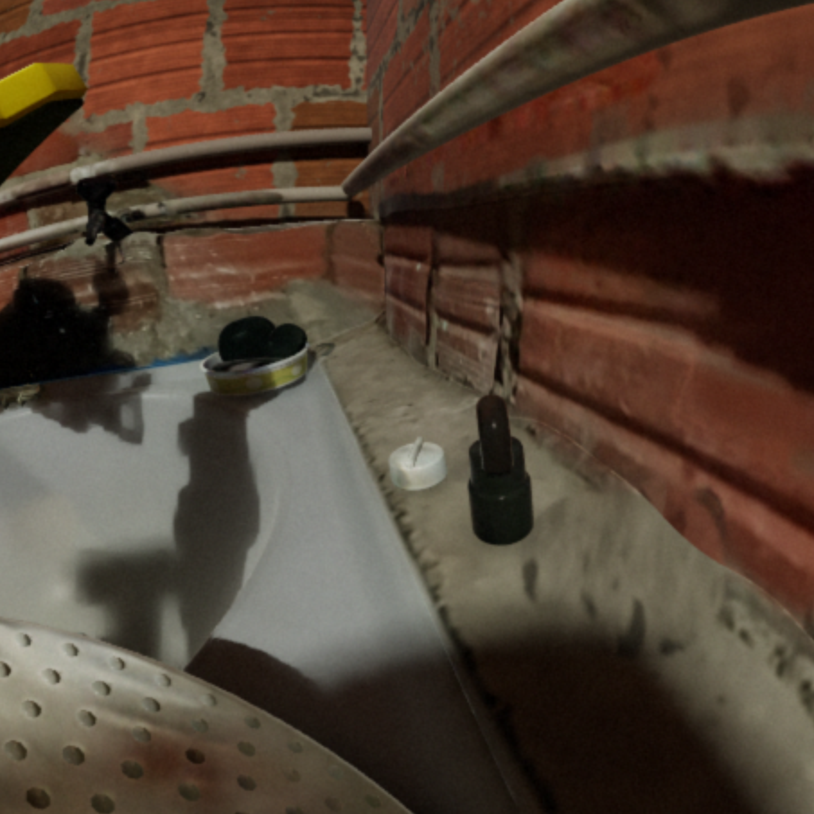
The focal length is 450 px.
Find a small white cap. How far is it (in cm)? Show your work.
Position in the image: (408, 469)
Edge pixels: (390, 470), (445, 457)
Size in the image = sqrt((445 - 390)^2 + (470 - 457)^2) = 57 px
True size ≈ 2.6 cm
Distance from the camera = focal length * true size / size in the image = 450 * 2.6 / 57 = 20.5 cm
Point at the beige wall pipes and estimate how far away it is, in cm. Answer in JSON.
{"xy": [577, 35], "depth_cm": 8.2}
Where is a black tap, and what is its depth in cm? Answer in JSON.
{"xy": [96, 214], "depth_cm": 37.1}
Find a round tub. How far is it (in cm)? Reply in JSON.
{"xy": [293, 371], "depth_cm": 42.0}
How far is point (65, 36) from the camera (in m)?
0.346
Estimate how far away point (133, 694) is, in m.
0.062
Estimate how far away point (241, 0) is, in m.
0.411
